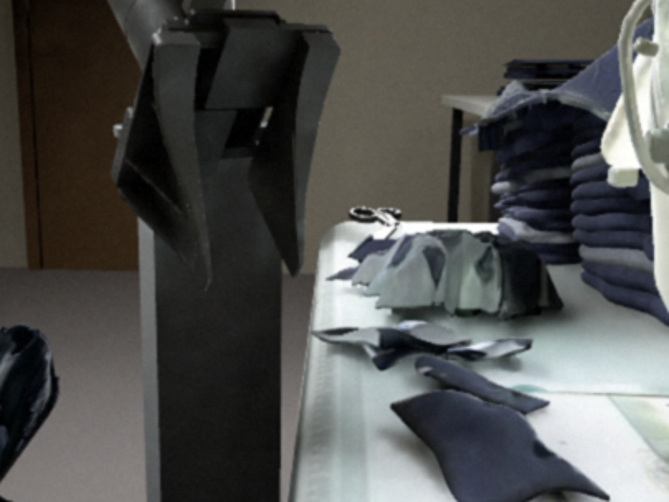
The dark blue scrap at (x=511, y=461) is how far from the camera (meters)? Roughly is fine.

0.37 m

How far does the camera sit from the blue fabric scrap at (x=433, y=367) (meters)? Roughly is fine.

0.47 m

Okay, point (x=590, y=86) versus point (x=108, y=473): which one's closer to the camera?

point (x=590, y=86)

